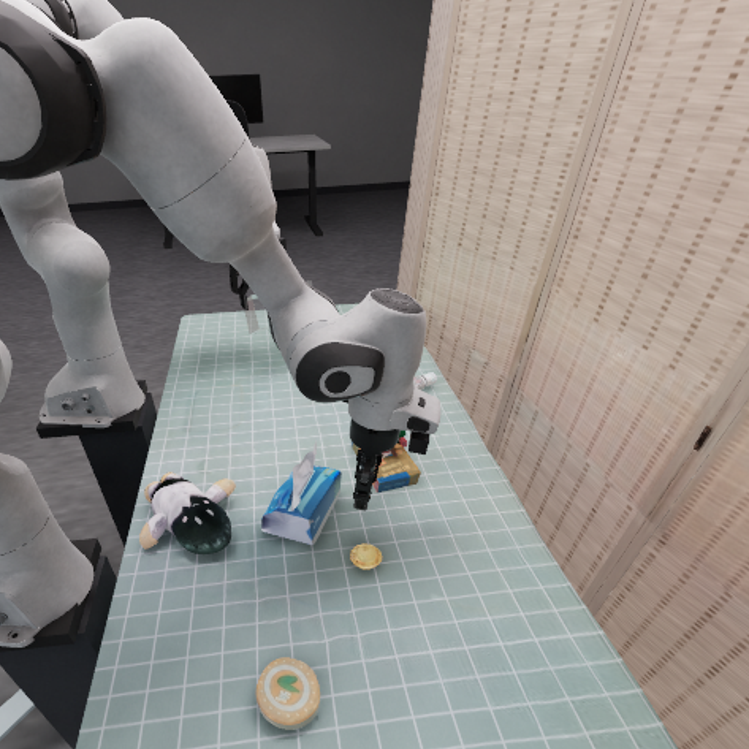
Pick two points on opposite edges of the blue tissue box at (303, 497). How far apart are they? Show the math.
Physical size ~ 14.1 cm
Edges: (285, 537), (320, 465)
Apparent size = sqrt((320 - 285)**2 + (537 - 465)**2) = 80 px
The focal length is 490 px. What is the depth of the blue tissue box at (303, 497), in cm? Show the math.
Depth = focal length * physical size / apparent size = 490 * 14.1 / 80 = 86.4 cm
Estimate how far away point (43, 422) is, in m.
1.054
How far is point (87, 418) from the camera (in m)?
1.057
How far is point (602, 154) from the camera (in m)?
0.983
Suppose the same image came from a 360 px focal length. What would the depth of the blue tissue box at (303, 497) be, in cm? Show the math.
Depth = focal length * physical size / apparent size = 360 * 14.1 / 80 = 63.5 cm
